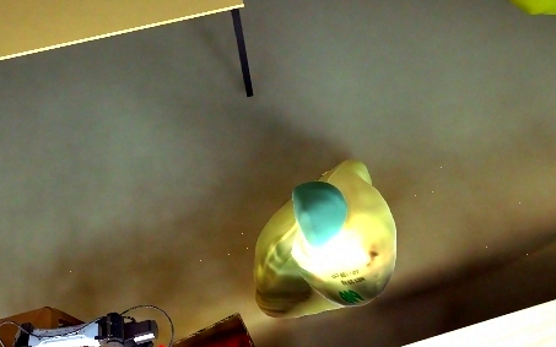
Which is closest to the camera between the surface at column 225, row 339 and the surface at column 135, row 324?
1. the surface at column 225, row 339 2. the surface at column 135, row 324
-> 2
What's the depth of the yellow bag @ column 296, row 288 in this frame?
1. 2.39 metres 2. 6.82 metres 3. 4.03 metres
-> 1
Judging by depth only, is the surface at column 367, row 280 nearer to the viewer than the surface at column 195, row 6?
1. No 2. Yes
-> 2
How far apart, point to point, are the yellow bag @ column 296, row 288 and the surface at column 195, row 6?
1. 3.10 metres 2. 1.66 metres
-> 2
